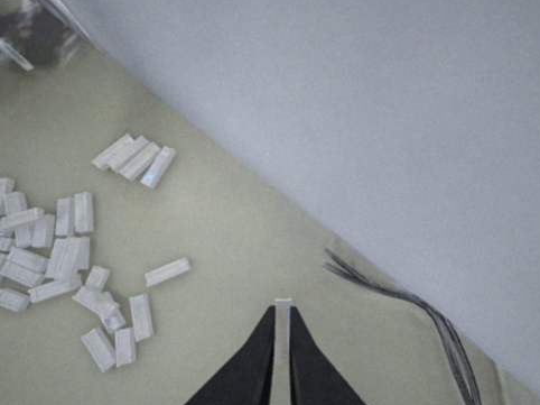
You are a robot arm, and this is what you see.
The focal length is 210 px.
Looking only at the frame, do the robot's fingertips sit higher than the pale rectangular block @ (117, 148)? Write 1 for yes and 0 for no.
0

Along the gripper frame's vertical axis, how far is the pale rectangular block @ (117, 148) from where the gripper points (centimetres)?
up 7.4 cm

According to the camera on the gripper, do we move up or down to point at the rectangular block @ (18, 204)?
up

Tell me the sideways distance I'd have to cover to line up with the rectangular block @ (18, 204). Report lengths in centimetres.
left 17.3 cm

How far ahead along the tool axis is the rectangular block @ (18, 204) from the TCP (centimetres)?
roughly 5.2 cm

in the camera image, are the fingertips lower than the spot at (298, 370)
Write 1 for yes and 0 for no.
0

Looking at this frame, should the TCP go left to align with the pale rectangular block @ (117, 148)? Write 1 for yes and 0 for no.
1

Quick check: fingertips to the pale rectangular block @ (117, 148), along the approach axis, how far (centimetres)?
roughly 7.8 cm

